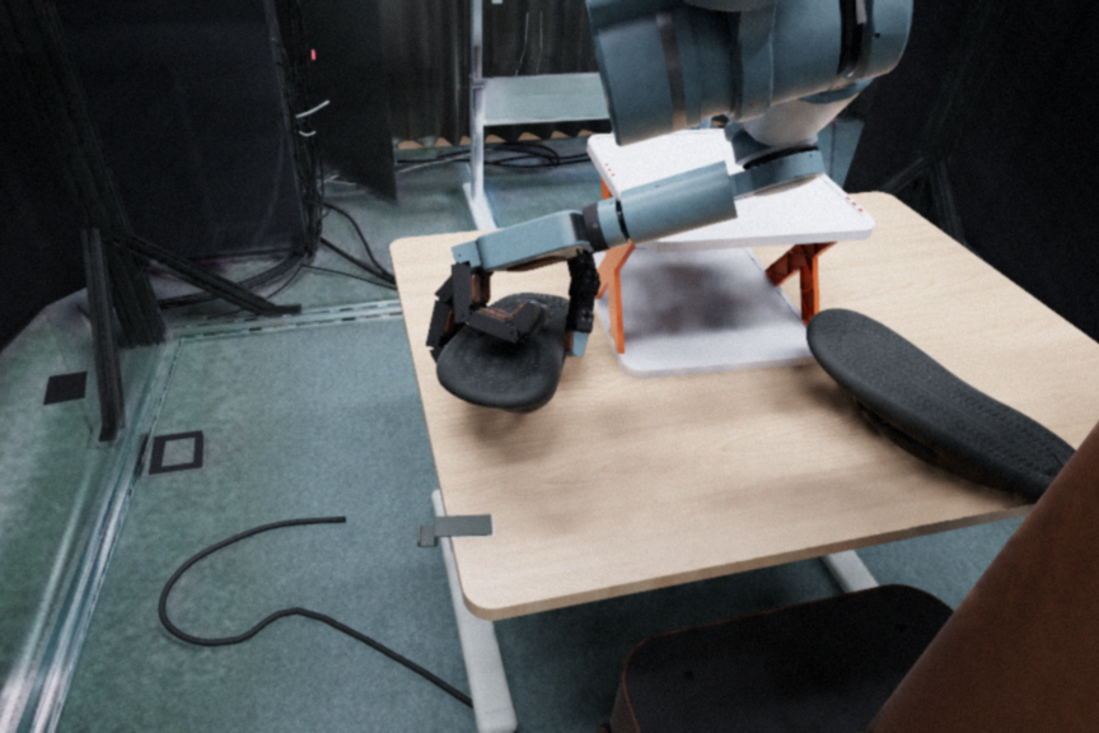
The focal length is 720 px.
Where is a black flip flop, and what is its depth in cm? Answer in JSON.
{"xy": [991, 454], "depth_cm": 66.0}
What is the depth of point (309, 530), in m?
1.36
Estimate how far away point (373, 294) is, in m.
1.97
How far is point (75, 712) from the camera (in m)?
1.10
